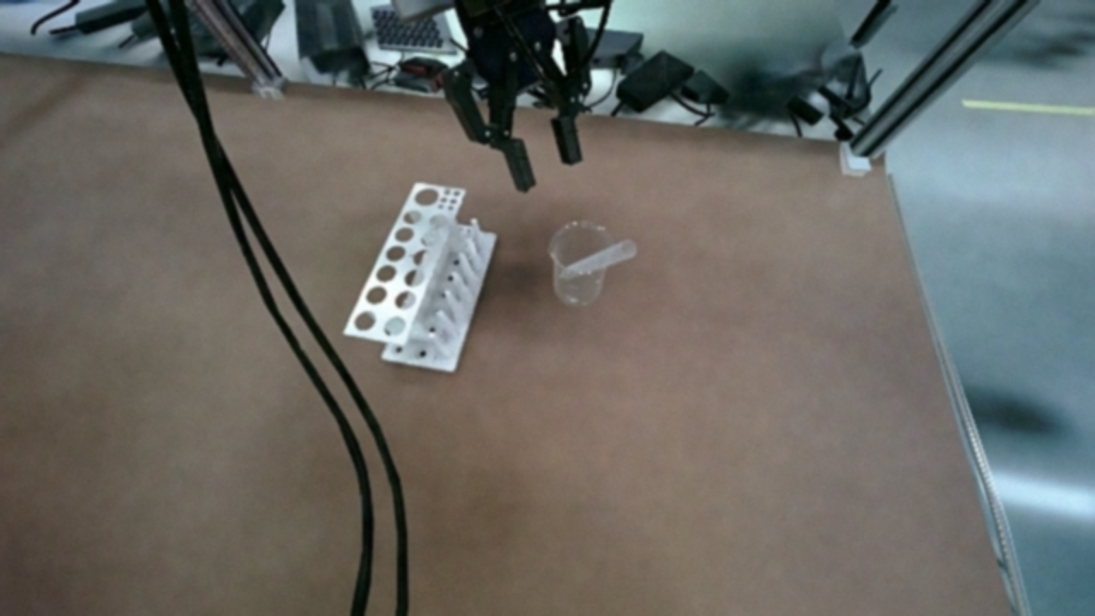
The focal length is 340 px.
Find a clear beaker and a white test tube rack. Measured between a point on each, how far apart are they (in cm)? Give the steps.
Clear beaker: at (565, 240), depth ≈ 44.1 cm
White test tube rack: at (457, 317), depth ≈ 46.6 cm
Difference in the image plane ≈ 17.8 cm
Depth difference = 46.6 - 44.1 = 2.5 cm
Straight-line distance = √(difference in the image plane² + depth difference²) = √(17.8² + 2.5²) = 18.0 cm
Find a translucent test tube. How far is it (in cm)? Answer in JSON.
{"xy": [625, 248], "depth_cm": 35.1}
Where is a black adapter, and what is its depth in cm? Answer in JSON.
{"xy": [697, 91], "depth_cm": 65.3}
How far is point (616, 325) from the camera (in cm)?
47.2
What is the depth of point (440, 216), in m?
0.447
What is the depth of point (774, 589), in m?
0.345
